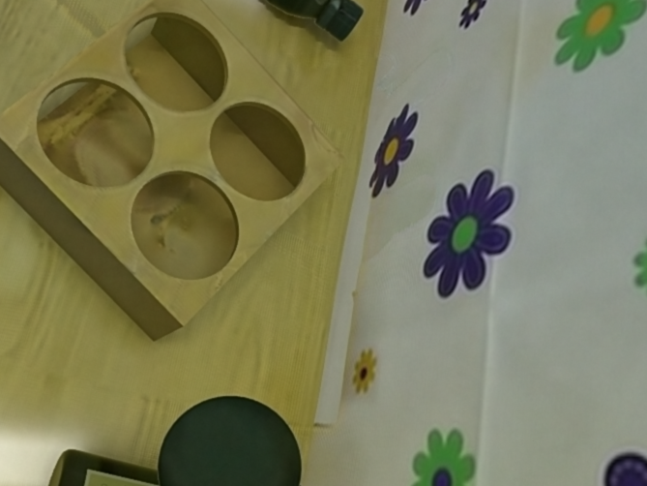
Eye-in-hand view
the light wooden bottle rack near (189, 202) depth (m) = 0.453
far object the dark green oil bottle near (232, 461) vs the spot at (338, 0) = spot at (338, 0)
the spot at (250, 136) z distance from camera (m) = 0.491
farther from camera (the spot at (187, 314) vs the spot at (279, 112)) = spot at (279, 112)
distance camera to the spot at (94, 184) (m) = 0.421
spatial distance the light wooden bottle rack near (189, 202) to the dark green oil bottle near (232, 461) (m) = 0.335
